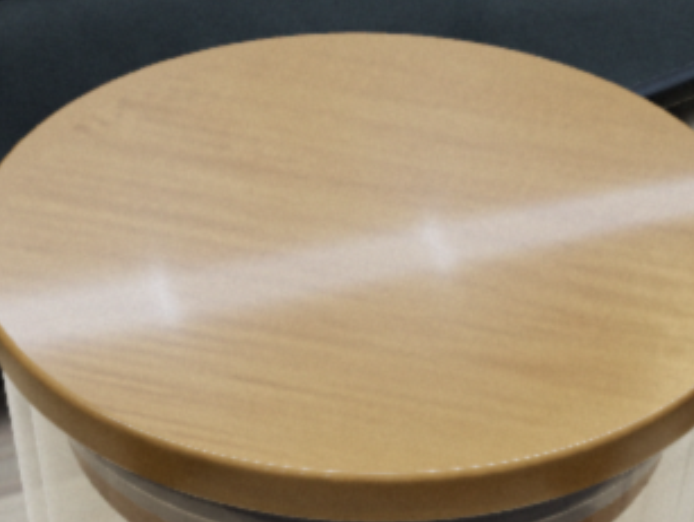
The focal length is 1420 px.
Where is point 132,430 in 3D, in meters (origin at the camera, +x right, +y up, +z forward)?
(-0.015, -0.012, 0.099)

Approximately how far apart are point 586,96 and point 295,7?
0.37 m

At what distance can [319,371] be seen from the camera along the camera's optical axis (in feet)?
0.34

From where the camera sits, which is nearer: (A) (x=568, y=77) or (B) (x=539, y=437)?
(B) (x=539, y=437)

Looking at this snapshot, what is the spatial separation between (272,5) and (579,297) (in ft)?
1.31

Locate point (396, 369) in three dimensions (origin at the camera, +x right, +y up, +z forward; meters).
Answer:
(0.004, -0.008, 0.105)

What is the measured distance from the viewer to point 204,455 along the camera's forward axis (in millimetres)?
97

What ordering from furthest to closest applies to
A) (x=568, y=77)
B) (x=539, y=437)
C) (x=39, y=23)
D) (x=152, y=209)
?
(x=39, y=23)
(x=568, y=77)
(x=152, y=209)
(x=539, y=437)

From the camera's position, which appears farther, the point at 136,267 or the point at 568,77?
the point at 568,77

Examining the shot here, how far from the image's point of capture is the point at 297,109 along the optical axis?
0.449ft

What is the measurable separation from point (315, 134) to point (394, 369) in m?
0.04

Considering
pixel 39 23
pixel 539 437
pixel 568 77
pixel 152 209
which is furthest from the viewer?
pixel 39 23

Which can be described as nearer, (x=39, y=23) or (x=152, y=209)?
(x=152, y=209)

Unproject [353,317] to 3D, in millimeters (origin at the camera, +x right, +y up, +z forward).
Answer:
(1, -4, 110)

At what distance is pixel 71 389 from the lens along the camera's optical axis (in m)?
0.10

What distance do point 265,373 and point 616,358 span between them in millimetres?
26

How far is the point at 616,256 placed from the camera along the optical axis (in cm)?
11.7

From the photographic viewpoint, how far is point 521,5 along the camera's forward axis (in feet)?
1.64

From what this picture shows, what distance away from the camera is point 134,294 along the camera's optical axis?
112 millimetres

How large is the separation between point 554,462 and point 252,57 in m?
0.06

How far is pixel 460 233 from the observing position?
119 millimetres

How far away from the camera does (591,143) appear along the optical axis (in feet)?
0.43

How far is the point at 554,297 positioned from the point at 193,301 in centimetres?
2.9
